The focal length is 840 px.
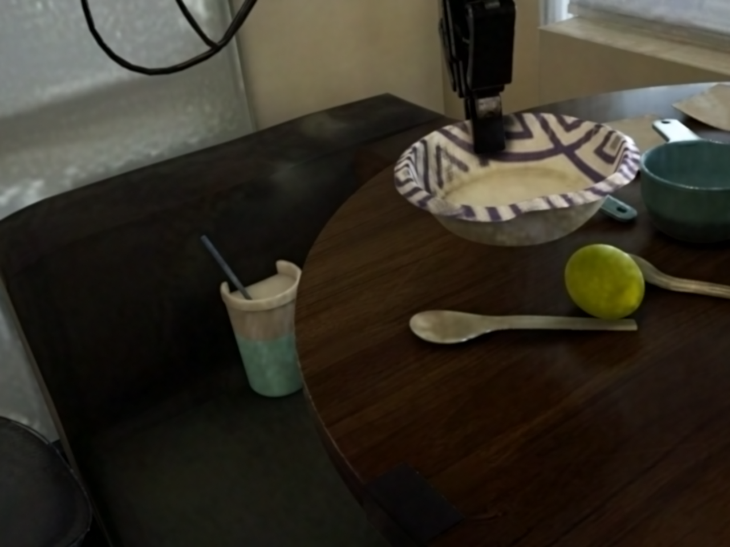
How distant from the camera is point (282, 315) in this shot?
1.580m

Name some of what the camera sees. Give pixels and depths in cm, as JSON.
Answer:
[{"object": "large teal measuring cup", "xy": [697, 212], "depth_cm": 59.8}, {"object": "paper napkin", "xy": [712, 99], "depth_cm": 87.9}, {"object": "small teal measuring cup", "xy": [627, 213], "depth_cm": 67.0}, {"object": "patterned dish", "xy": [498, 201], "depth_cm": 55.0}, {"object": "cream utensil", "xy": [668, 282], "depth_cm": 58.3}, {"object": "cream spoon", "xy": [454, 331], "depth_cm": 56.2}]

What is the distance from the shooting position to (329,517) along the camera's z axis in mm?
1399

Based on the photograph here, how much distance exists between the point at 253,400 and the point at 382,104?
725 mm

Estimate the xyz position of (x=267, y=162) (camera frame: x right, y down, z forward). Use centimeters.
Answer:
(-19.6, -22.2, 167.7)

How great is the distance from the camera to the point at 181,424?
1646 mm

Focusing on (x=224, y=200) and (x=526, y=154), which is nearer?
(x=526, y=154)

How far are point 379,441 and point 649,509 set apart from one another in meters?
0.149

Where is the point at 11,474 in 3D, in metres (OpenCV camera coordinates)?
(-0.607, 0.346, 1.437)

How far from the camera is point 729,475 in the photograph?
1.416 ft

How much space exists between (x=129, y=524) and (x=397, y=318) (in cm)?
102.8

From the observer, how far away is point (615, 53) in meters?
1.672

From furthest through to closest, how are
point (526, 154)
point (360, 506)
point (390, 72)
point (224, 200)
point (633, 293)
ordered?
point (390, 72) → point (224, 200) → point (360, 506) → point (526, 154) → point (633, 293)

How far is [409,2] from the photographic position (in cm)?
207.9

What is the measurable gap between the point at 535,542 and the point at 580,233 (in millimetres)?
316

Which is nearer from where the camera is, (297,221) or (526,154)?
(526,154)

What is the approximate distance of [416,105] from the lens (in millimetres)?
1879

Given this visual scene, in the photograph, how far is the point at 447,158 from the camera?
22.44 inches
